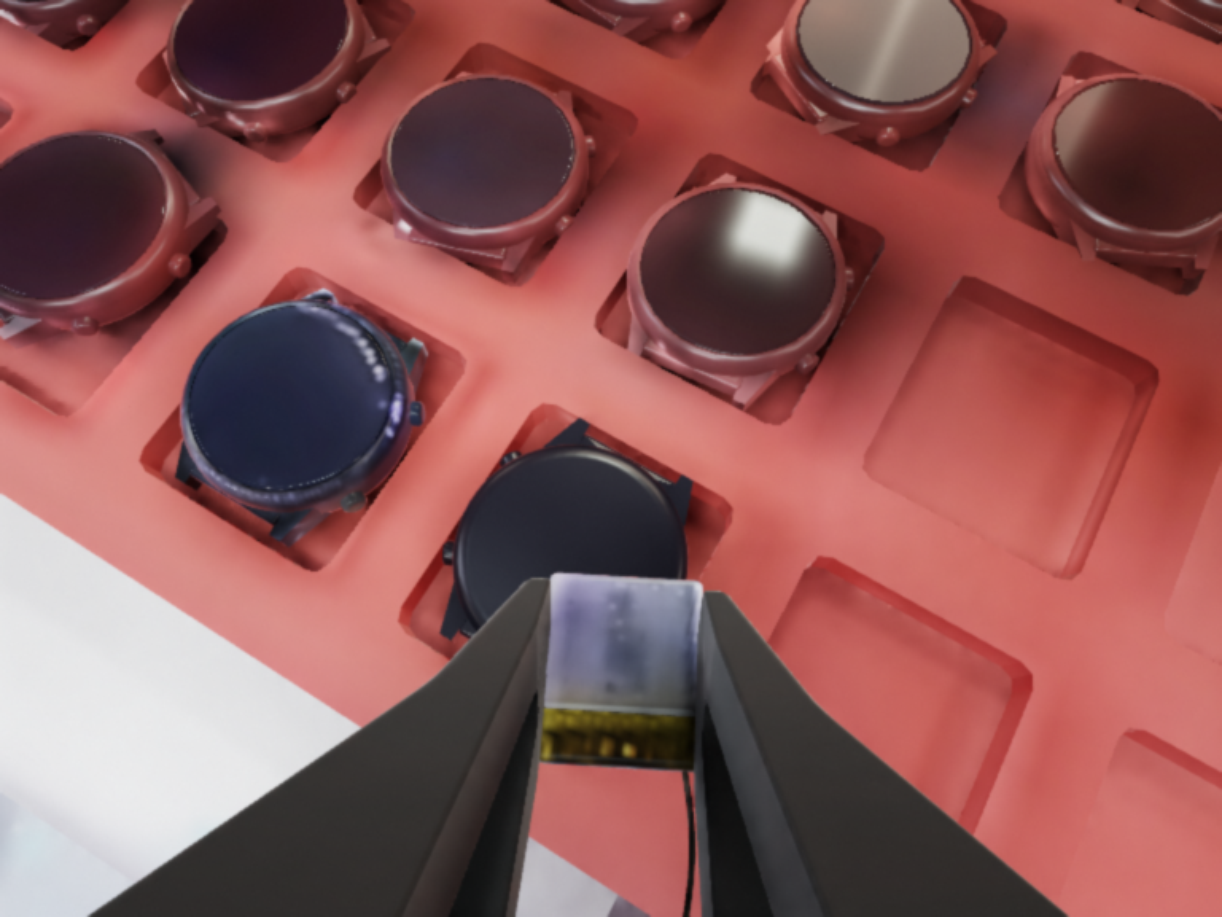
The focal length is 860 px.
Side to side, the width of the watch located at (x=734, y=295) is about 5 cm.
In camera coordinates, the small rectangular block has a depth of 12 cm.
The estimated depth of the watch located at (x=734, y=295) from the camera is 19 cm.
